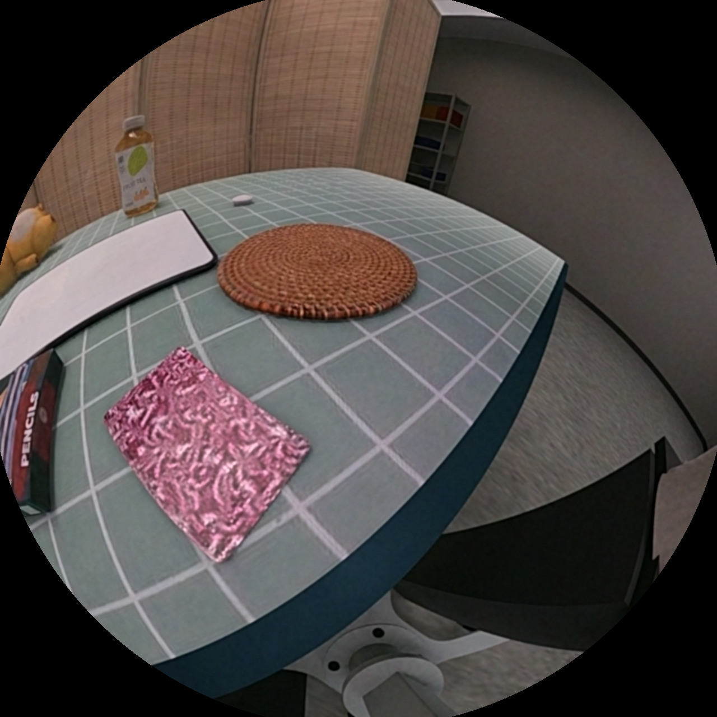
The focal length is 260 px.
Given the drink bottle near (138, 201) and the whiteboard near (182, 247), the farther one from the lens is the drink bottle.
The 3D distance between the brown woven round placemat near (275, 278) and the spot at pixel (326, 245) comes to 0.063 m.
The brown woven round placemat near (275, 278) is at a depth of 0.150 m.
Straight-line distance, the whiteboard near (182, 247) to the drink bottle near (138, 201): 0.272 m.
